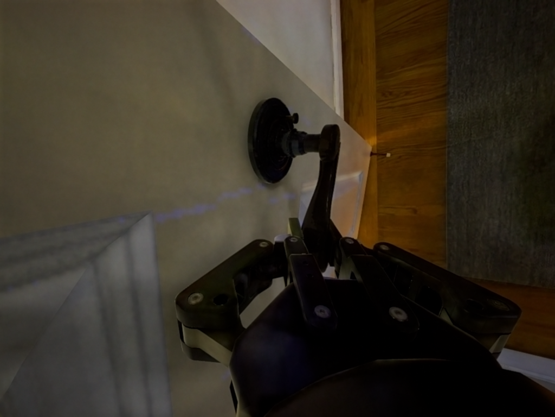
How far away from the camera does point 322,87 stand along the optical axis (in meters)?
0.709

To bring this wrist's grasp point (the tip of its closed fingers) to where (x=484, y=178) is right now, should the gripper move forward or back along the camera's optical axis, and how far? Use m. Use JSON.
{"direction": "forward", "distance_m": 0.591}

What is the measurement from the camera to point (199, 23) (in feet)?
0.308

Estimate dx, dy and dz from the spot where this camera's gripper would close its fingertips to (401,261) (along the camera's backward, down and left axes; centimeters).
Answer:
(6.3, 1.0, -3.9)

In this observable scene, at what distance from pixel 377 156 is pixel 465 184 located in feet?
1.135

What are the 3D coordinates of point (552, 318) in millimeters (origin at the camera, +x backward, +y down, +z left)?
(-745, 412, -1024)

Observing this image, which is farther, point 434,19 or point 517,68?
point 434,19

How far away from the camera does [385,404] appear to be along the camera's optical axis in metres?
0.029

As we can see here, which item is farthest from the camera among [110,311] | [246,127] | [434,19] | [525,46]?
[434,19]

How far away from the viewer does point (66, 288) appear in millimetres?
75

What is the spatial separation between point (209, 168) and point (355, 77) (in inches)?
41.62

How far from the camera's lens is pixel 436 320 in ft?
0.238

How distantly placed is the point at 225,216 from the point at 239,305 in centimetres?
5.6

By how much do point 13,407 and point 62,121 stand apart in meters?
0.090

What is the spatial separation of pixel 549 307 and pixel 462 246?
33.3 cm

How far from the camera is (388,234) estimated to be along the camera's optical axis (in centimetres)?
96.4

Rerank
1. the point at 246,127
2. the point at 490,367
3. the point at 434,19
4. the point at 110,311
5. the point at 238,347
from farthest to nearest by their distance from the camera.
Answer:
1. the point at 434,19
2. the point at 246,127
3. the point at 110,311
4. the point at 238,347
5. the point at 490,367

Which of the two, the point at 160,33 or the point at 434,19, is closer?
the point at 160,33

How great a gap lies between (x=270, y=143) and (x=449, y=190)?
0.973 meters

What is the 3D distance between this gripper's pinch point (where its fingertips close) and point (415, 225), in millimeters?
949

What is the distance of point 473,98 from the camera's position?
73.4 centimetres

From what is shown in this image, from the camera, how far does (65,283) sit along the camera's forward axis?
7.5cm

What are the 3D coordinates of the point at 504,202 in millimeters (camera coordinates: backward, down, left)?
(-745, -21, -848)

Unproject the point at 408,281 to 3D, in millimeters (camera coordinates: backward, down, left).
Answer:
(-109, 40, -72)

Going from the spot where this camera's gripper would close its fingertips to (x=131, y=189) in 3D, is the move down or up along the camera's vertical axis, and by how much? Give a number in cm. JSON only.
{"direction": "up", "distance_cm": 2.5}

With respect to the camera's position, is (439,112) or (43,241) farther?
(439,112)

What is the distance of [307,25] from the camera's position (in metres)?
0.580
